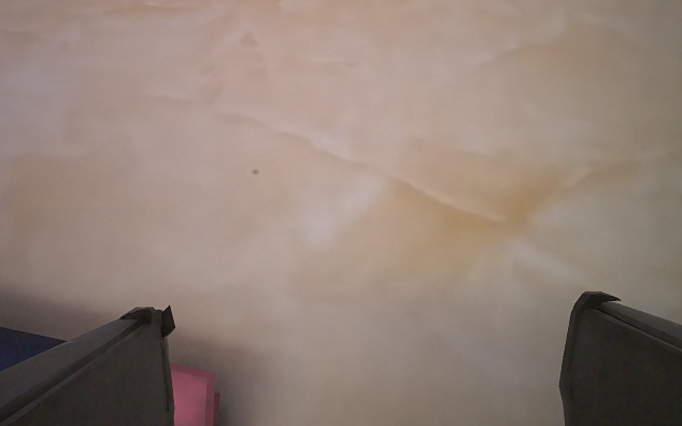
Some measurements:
Compute the depth of the spot at x=551, y=103 in camera coordinates. Answer: 19.7 cm
depth of the spot at x=478, y=109 Answer: 19.5 cm
What's the range from the camera to the spot at x=95, y=43? Answer: 20.9 cm
From where this photo was taken, how far away is the spot at x=267, y=135? Answer: 18.9 cm
How far is the spot at x=95, y=43 to the spot at x=478, y=109? Answer: 10.0 cm
